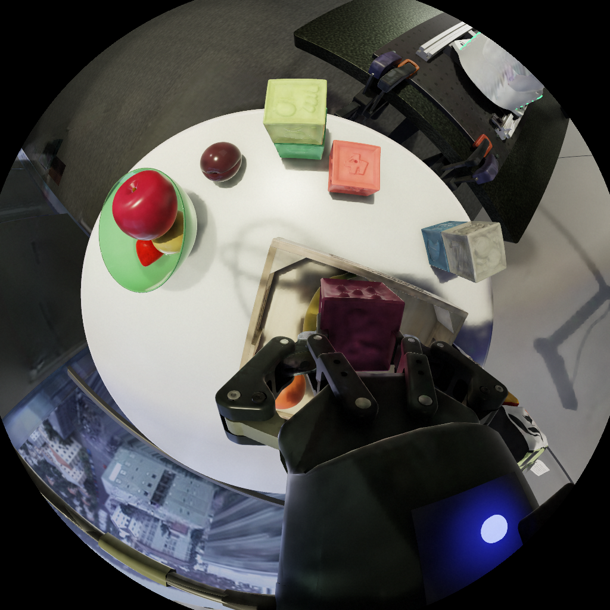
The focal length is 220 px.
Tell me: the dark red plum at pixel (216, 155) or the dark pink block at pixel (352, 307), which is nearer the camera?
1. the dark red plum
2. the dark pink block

2. the dark pink block

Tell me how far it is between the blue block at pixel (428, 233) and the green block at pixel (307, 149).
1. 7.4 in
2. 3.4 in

1. 7.4 in

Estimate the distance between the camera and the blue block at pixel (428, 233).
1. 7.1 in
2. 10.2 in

2. 10.2 in

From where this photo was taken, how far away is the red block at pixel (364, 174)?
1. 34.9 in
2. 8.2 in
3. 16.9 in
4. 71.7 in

2. 8.2 in

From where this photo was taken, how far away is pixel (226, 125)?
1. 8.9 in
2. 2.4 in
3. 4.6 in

1. 8.9 in

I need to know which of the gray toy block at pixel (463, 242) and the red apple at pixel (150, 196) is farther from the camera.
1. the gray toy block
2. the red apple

1. the gray toy block

